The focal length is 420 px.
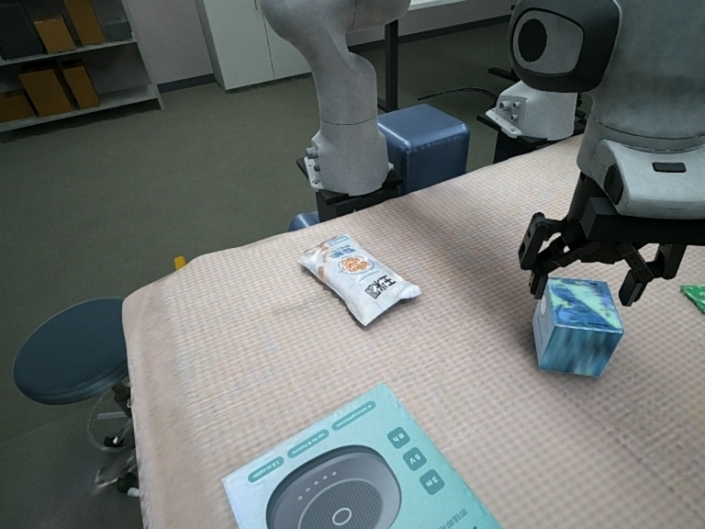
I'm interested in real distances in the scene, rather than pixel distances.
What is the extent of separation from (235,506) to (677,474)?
1.375ft

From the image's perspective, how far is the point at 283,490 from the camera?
327mm

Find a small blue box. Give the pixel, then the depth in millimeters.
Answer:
(590, 330), 450 millimeters

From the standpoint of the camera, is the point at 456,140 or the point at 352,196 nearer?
the point at 352,196

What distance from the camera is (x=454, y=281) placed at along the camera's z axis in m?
0.64

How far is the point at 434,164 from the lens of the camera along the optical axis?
1026 mm

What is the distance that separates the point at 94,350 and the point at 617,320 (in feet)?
3.23

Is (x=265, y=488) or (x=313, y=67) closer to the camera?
(x=265, y=488)

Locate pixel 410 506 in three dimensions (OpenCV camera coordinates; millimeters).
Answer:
(44, 181, 313)

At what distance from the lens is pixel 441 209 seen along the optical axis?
79.1cm

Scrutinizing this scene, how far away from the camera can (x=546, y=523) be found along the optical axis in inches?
15.18

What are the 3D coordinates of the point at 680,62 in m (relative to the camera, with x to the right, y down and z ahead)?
(0.220, -0.135, 0.280)

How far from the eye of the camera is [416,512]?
12.18 inches

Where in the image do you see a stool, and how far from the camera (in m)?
[83,340], 0.947 m

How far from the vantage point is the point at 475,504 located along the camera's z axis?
1.020 feet

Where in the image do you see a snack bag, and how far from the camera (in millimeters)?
(359, 281), 605 millimeters

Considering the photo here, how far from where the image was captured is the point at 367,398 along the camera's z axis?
1.261 ft

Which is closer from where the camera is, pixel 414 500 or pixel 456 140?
pixel 414 500

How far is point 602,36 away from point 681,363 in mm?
409

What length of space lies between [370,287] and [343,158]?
0.31 m
